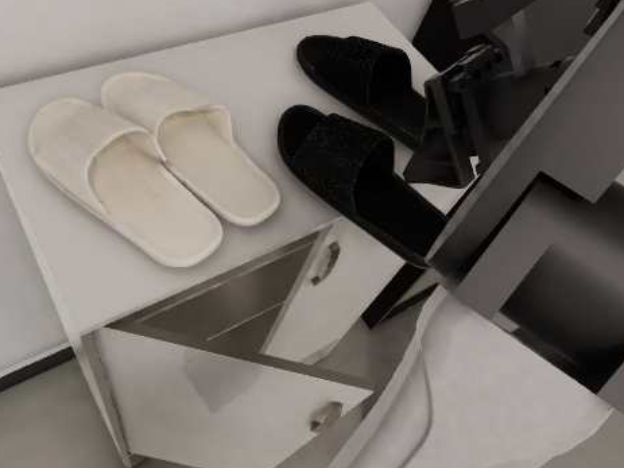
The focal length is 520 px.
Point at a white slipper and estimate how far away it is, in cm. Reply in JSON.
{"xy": [171, 231], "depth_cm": 52.5}
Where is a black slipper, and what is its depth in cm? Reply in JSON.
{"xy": [345, 180], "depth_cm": 55.5}
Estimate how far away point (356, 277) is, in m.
0.872
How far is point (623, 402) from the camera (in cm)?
16.3
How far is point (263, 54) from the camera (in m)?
0.705
